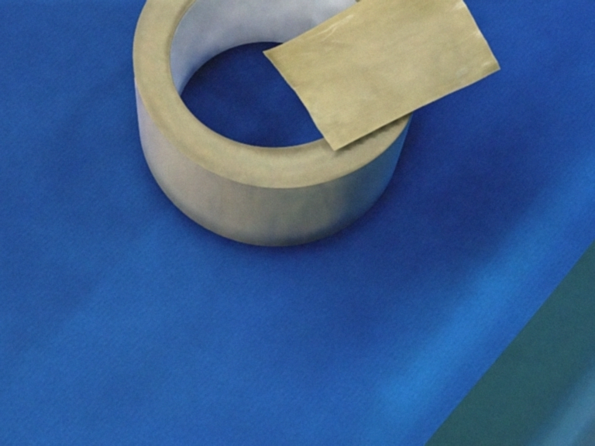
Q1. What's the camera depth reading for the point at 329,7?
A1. 640 millimeters

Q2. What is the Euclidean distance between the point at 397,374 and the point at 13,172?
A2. 170 millimeters

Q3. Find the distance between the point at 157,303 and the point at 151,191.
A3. 47 millimeters

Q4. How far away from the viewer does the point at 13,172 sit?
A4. 645 millimeters

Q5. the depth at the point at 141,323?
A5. 623 millimeters

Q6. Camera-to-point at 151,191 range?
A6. 645 millimeters

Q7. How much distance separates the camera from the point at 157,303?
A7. 626 millimeters

